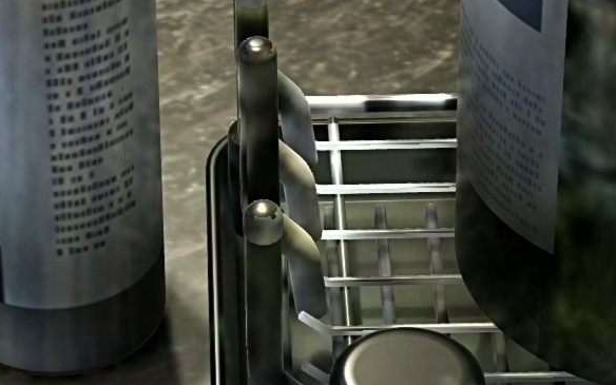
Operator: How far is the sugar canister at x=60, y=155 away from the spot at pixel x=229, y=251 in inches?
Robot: around 3.7 inches
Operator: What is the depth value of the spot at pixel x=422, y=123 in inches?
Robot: around 43.8 inches
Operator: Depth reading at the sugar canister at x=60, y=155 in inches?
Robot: around 39.7 inches
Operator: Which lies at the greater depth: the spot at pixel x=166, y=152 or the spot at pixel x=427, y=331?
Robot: the spot at pixel x=166, y=152
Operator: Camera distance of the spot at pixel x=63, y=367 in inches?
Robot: around 42.0 inches
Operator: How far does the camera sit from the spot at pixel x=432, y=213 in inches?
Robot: around 43.7 inches
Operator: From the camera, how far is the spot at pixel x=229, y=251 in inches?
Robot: around 42.6 inches
